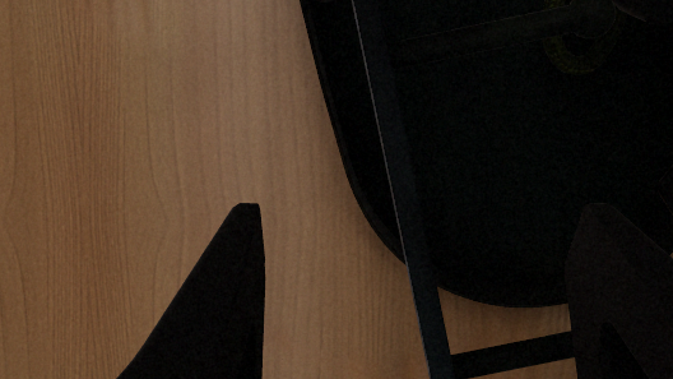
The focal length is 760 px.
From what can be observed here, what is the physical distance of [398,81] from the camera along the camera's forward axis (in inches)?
12.70

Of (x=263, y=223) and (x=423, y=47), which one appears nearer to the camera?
(x=423, y=47)

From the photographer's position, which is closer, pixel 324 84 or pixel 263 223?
pixel 324 84

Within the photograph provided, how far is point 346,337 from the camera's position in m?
0.34

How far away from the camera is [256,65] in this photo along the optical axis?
0.33 m

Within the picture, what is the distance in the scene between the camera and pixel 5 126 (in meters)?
0.33

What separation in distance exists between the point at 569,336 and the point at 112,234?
234mm

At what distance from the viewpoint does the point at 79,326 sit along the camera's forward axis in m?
0.35

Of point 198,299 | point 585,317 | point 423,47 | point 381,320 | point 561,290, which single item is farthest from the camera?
point 381,320

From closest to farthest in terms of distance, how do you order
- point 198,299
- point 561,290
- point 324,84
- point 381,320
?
point 198,299, point 324,84, point 561,290, point 381,320

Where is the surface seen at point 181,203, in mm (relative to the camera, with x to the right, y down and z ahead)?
(-69, 6, 336)

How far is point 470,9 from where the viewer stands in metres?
0.32

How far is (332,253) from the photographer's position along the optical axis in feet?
1.11

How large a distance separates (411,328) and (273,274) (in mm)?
67

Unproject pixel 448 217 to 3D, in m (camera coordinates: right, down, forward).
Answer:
(0.049, 0.012, 0.332)

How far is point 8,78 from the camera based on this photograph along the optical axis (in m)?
0.33

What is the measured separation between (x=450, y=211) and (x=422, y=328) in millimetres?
187

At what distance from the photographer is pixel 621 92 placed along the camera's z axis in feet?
1.06

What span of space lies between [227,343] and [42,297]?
0.30 meters

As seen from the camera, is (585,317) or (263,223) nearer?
(585,317)

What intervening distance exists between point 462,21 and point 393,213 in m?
0.09

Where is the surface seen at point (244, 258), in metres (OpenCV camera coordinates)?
(-0.010, 0.008, 0.083)

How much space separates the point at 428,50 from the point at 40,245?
250 millimetres
